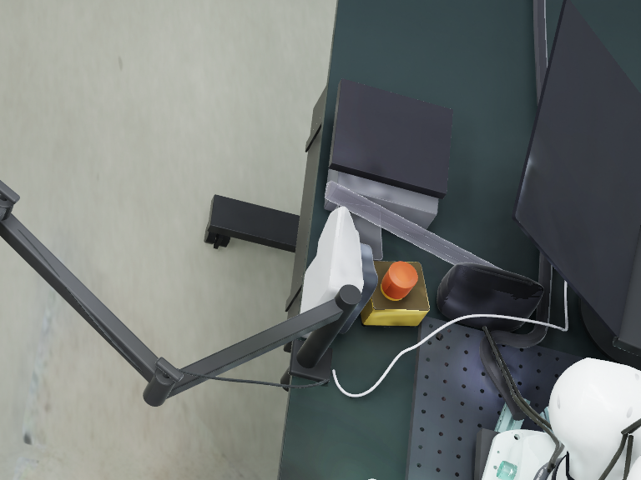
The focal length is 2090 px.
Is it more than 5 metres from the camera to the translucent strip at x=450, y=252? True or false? false
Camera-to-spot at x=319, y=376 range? The distance between the lens and the spot at x=319, y=376 is 2.62 metres.
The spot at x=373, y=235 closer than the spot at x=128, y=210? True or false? true
